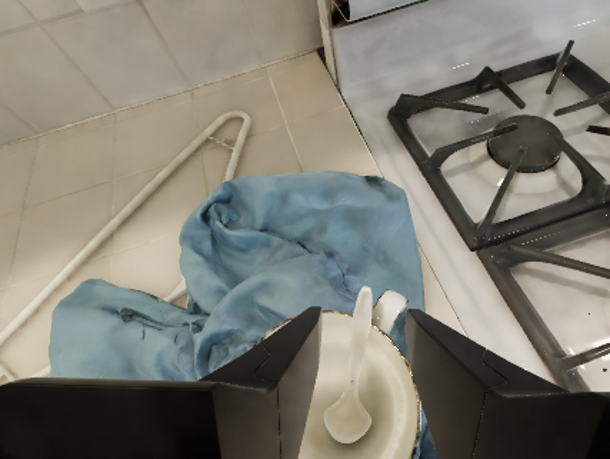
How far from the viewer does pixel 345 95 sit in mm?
429

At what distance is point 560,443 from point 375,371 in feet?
0.637

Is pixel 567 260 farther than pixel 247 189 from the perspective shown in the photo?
No

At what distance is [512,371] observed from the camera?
56mm

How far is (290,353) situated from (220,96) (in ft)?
1.513

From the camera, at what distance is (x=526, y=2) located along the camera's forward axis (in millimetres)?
389

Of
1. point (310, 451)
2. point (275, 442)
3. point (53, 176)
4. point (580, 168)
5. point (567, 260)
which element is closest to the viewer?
point (275, 442)

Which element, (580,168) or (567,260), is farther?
(580,168)

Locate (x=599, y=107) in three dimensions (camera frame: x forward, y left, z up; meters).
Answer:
(0.345, -0.365, 0.146)

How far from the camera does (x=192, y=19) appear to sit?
1.399 ft

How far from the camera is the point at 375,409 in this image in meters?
0.206

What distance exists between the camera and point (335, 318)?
6.25 inches

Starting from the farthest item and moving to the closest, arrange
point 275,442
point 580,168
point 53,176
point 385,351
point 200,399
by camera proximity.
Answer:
1. point 53,176
2. point 580,168
3. point 385,351
4. point 275,442
5. point 200,399

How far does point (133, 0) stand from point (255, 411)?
0.486 meters

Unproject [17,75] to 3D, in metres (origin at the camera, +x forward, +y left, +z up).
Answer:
(0.438, 0.336, 0.178)

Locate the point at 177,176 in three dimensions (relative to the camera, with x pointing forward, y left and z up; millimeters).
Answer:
(396, 145, 57)

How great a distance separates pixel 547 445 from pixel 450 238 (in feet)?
0.911

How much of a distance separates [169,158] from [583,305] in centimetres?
48.2

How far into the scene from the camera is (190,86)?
48.9cm

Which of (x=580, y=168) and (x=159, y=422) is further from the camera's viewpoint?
(x=580, y=168)

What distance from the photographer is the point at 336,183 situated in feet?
0.936

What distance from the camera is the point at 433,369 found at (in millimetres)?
73

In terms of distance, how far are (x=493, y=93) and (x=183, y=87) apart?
43.0cm
